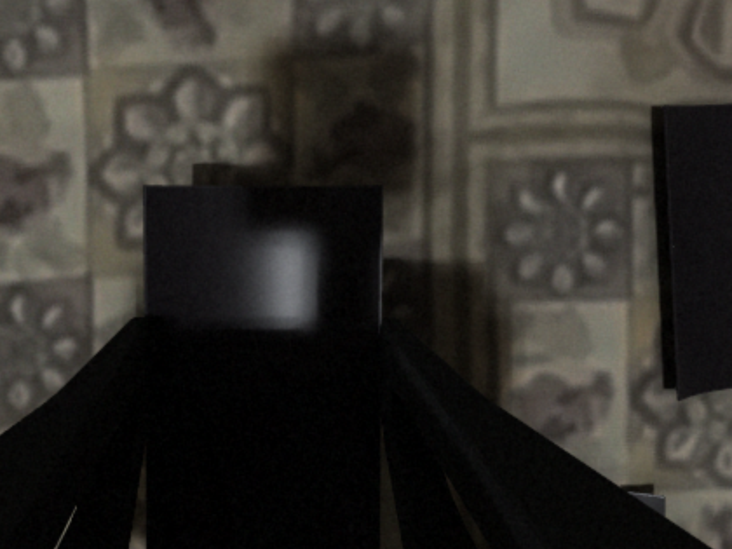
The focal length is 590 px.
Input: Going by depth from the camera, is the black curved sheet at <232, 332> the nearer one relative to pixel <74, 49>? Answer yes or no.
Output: yes
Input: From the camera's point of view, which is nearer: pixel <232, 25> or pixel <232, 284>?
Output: pixel <232, 284>
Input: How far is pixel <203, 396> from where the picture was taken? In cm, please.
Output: 12.3 cm
